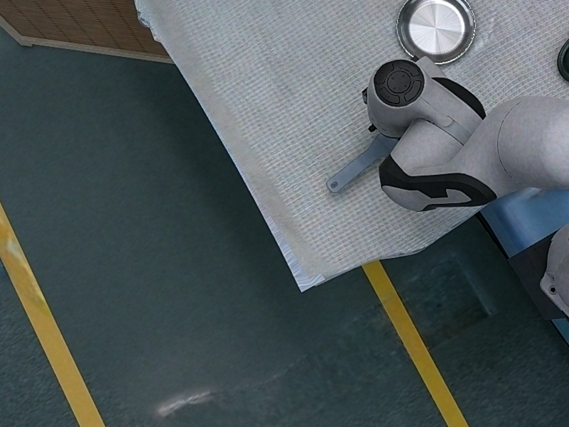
Does the blue-gray utensil near [357, 164] lie beyond 10 feet of the camera?
1. Yes 2. No
2
How far do you reckon the plate near [439, 27] is from the spot at pixel [479, 168]?
1. 1 foot 2. 2 feet
2
Figure out whether the spot at pixel [408, 126] or the plate near [439, 27] is nearer the camera.
1. the plate near [439, 27] 2. the spot at pixel [408, 126]
2
Need depth of the spot at pixel [479, 168] from the camera.
1. 2 feet 2. 4 feet 3. 1 foot
2
